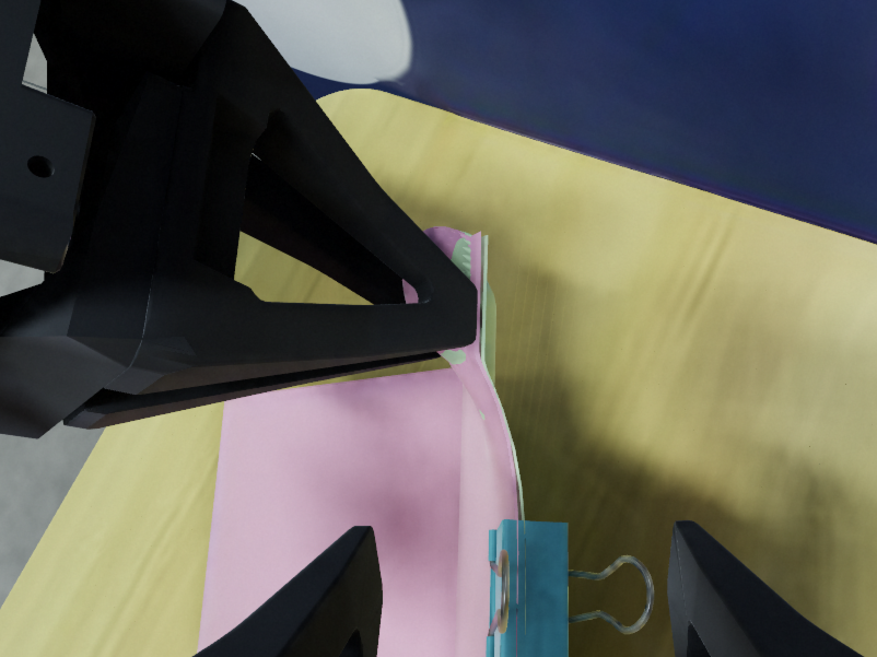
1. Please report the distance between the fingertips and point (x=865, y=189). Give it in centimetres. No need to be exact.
20
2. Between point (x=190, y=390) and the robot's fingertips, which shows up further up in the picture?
Point (x=190, y=390)
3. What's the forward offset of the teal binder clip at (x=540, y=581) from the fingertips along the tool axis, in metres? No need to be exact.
0.04
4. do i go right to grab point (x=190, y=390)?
No
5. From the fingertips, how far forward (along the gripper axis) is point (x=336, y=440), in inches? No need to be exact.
6
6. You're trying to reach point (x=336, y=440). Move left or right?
left
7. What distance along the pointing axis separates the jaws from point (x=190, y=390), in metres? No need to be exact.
0.04
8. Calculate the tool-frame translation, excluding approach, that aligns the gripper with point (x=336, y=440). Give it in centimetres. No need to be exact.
left by 7, down by 9
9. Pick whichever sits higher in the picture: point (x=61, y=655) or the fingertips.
The fingertips
